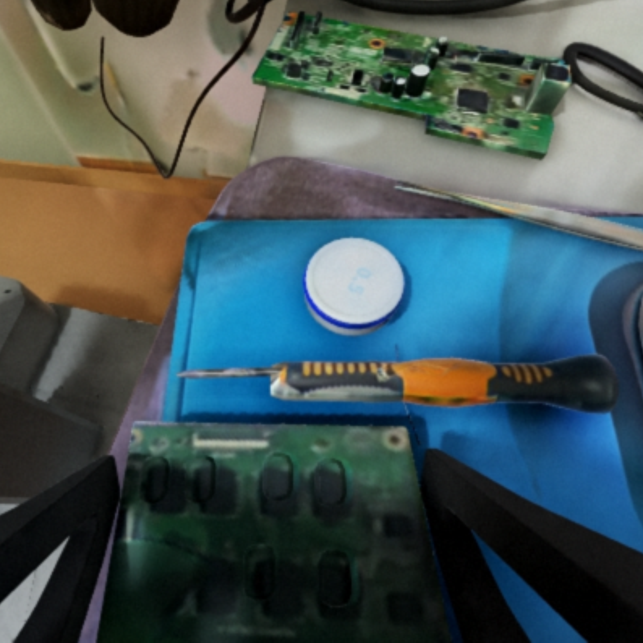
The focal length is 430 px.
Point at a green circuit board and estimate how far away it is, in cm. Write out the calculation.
Position in the image: (460, 91)
Edges: (268, 46), (553, 110)
Size in the image = sqrt((553 - 268)^2 + (110 - 46)^2) = 292 px
Actual size ≈ 13.8 cm
Depth = focal length * actual size / size in the image = 430 * 13.8 / 292 = 20.3 cm
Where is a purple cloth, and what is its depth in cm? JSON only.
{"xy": [318, 200], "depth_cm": 17.8}
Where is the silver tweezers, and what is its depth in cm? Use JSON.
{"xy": [570, 225], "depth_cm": 16.0}
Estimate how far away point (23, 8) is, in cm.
78.0
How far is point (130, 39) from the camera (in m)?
0.801
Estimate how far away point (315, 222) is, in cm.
17.2
